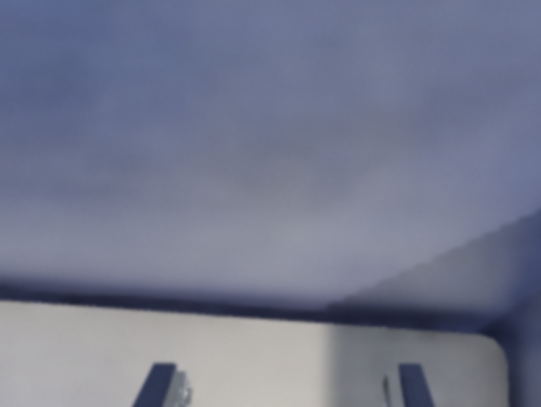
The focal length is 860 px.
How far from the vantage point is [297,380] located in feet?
1.229

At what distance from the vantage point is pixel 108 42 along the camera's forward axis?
170 millimetres

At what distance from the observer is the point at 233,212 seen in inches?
10.57

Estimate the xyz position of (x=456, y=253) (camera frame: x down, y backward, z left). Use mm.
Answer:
(17, -293, -63)

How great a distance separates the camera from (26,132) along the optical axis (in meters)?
0.219

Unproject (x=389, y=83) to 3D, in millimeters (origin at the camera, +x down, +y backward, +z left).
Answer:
(-25, -177, -25)

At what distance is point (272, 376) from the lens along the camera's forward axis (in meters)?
0.375

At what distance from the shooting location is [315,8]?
0.152 metres

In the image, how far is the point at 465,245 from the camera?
28.4 centimetres

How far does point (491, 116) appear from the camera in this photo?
0.618 feet

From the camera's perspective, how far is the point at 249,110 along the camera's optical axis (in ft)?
0.642
